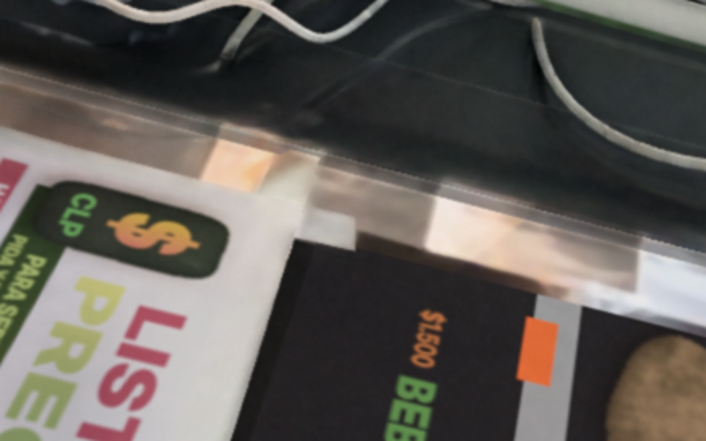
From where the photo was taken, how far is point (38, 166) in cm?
55.3

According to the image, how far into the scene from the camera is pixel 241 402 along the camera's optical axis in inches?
18.80

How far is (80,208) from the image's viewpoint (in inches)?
21.20

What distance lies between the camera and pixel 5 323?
49.2cm

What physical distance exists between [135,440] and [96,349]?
0.044 metres

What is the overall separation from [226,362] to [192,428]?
0.110 ft

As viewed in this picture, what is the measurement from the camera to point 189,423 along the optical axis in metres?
0.468

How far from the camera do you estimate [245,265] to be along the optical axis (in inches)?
20.72

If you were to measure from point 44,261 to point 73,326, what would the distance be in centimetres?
3.6

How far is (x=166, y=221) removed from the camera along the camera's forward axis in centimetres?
53.9

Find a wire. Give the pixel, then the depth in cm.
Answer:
(640,146), 57.6 cm

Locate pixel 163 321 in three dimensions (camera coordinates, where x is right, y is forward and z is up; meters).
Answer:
(-0.073, 0.501, -0.040)

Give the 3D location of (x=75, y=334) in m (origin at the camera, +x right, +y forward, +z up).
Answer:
(-0.105, 0.492, -0.044)

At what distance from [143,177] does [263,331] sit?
0.320 ft

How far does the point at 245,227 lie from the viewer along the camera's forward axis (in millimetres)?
541
